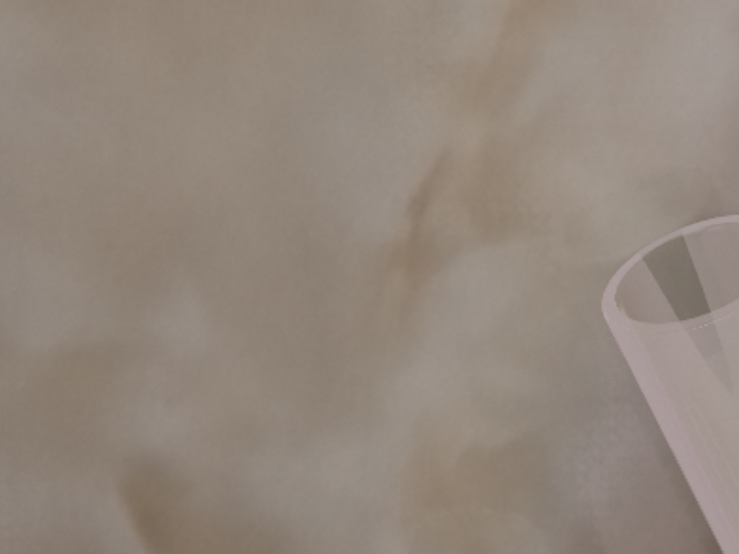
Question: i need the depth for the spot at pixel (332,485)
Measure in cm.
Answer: Approximately 8.8 cm.

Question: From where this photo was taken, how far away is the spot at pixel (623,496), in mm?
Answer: Around 92 mm.

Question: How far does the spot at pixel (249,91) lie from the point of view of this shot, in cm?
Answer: Depth: 7.6 cm.

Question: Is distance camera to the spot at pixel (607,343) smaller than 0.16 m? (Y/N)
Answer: Y

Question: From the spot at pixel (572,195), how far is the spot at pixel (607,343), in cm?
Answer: Just about 1.4 cm.

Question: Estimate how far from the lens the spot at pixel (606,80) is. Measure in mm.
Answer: Estimated at 79 mm.

